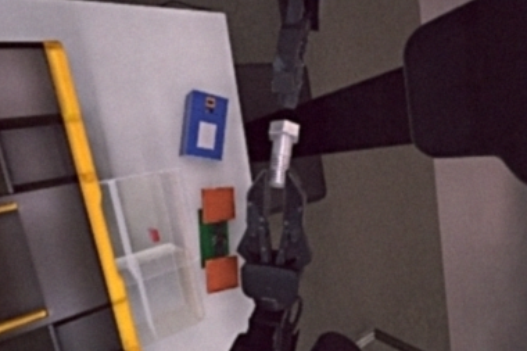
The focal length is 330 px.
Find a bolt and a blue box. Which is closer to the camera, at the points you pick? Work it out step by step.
Bolt: at (278, 172), depth ≈ 39.0 cm
Blue box: at (205, 122), depth ≈ 65.6 cm
Depths: 39.0 < 65.6
Answer: bolt
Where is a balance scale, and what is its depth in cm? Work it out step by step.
Pixel: (222, 265)
Edges: (215, 187), (220, 291)
Size in pixels = √((220 - 215)² + (291 - 187)²) = 104 px
Physical size ≈ 22.0 cm
Depth = focal length · physical size / size in pixels = 330 · 22.0 / 104 = 69.8 cm
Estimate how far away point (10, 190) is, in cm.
29.2
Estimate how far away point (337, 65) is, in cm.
170.4
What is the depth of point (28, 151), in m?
0.31
